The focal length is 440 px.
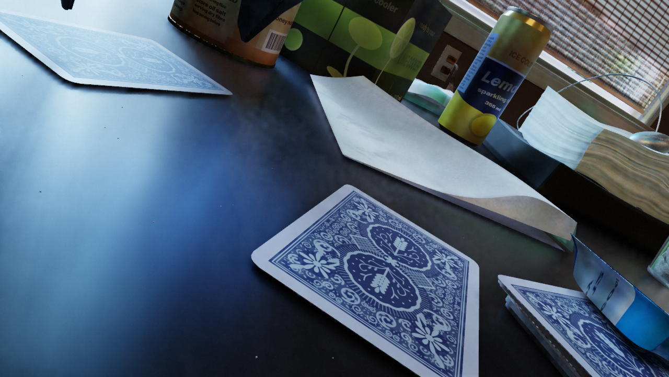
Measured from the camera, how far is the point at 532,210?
255 mm

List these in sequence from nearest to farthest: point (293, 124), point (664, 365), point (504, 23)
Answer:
point (664, 365), point (293, 124), point (504, 23)

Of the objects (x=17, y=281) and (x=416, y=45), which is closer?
(x=17, y=281)

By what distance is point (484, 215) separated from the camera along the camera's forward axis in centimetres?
24.9

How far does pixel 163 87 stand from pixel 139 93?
0.014 m

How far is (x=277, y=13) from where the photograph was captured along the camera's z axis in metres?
0.201

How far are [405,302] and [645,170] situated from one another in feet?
1.348

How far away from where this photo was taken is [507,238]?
0.774 feet

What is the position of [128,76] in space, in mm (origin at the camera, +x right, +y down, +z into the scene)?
(-82, -44, 174)

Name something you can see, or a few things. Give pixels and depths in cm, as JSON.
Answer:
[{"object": "snack bar wrapper", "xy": [630, 313], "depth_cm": 14.3}, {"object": "white rectangular sheet", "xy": [371, 144], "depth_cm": 26.6}]

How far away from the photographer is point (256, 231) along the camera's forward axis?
0.400 feet

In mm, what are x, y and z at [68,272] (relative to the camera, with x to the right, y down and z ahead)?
(-48, 15, 79)

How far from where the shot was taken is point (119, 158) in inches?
4.77

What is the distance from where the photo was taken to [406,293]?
0.127m

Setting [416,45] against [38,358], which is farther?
[416,45]

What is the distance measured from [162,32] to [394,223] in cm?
20.0

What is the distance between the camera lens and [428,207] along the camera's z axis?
0.712ft

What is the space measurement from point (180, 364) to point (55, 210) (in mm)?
45
